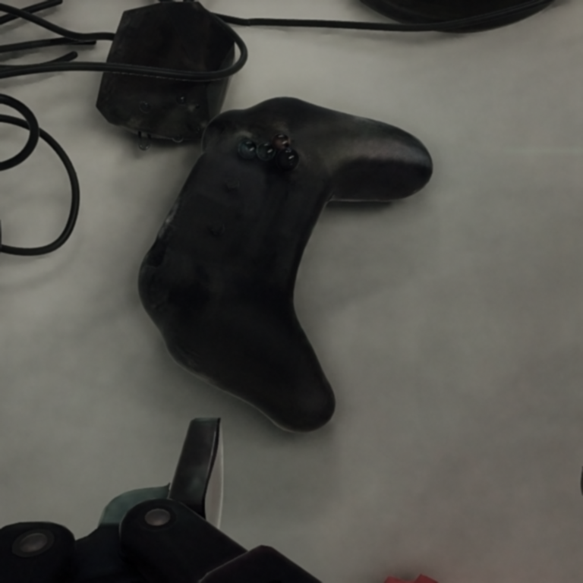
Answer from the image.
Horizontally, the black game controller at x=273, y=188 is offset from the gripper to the left.
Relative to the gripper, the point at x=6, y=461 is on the left.
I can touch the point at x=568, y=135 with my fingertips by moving 0.127m to the right, 0.068m up and 0.204m forward.
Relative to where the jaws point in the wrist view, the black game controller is 0.045m up.
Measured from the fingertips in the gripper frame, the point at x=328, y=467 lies 0.005m to the left, 0.077m down and 0.120m forward.
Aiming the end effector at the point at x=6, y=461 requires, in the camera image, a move down.
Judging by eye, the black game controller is 0.307m from the camera.
